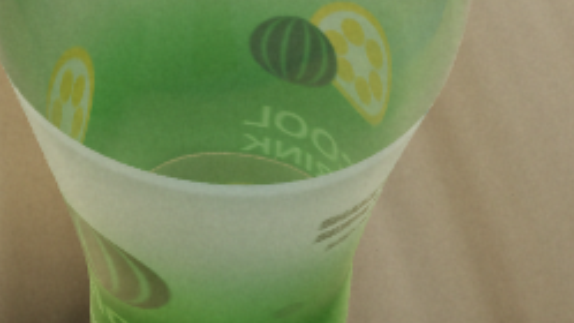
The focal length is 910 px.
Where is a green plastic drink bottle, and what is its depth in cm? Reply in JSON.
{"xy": [204, 21], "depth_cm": 9.2}
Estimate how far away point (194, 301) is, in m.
0.15
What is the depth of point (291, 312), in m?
0.16
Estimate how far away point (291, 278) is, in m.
0.14
